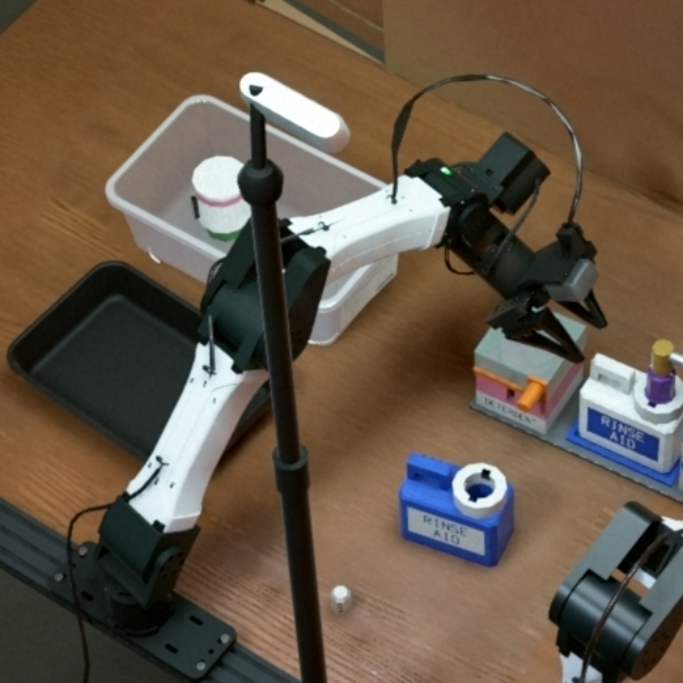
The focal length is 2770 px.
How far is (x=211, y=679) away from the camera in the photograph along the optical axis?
9.097ft

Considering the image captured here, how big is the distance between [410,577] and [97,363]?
44.2 centimetres

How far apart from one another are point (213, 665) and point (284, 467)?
1.612 ft

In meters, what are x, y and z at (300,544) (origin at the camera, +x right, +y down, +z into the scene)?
(-0.036, 0.178, 2.425)

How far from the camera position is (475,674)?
2779 millimetres

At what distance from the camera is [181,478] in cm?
266.9

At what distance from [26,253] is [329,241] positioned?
0.64m

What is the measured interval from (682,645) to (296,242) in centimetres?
58.4

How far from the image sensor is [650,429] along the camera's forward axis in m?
2.85

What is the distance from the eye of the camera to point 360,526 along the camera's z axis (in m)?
2.89

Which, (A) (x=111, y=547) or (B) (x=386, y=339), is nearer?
(A) (x=111, y=547)

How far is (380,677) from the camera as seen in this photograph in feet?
9.13

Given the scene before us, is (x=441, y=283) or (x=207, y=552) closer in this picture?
(x=207, y=552)

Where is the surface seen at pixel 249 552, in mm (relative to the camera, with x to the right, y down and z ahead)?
(-96, 220, 2879)

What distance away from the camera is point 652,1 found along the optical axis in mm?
2896

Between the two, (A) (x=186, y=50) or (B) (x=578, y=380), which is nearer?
(B) (x=578, y=380)

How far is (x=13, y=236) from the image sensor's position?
10.344ft
